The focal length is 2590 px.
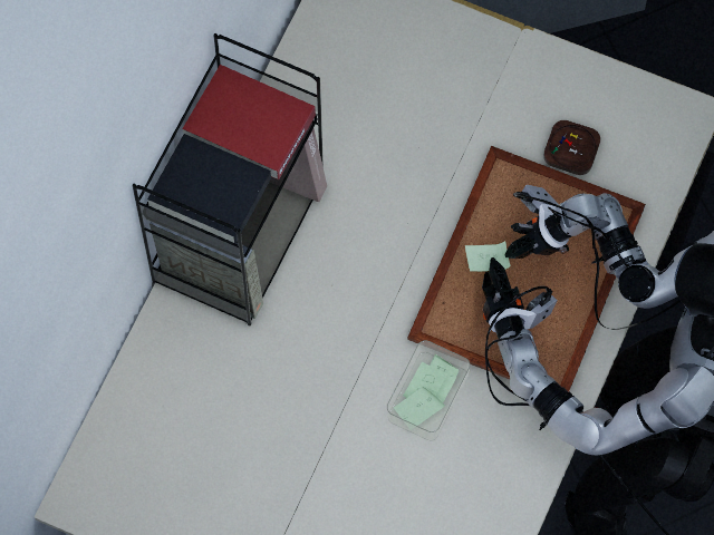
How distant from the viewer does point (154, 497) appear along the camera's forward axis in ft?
14.67

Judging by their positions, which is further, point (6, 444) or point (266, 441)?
point (266, 441)

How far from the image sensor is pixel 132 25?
3.85 m

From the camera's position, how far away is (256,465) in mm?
4493

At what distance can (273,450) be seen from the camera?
177.28 inches

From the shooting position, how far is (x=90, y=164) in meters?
3.94

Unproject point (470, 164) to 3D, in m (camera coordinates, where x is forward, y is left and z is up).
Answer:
(4.698, -0.205, 0.187)

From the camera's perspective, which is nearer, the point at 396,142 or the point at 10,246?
the point at 10,246

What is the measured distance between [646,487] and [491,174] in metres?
0.63

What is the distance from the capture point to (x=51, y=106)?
3625 millimetres

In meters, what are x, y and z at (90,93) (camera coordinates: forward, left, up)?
(3.785, 0.389, 0.255)

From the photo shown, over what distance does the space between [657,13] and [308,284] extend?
1416 millimetres

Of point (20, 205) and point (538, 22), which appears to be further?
point (538, 22)

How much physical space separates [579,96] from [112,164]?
106.3 cm

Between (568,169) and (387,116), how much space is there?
344 mm

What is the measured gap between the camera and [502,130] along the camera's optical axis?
472.2 cm

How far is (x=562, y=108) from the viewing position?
4.74 metres
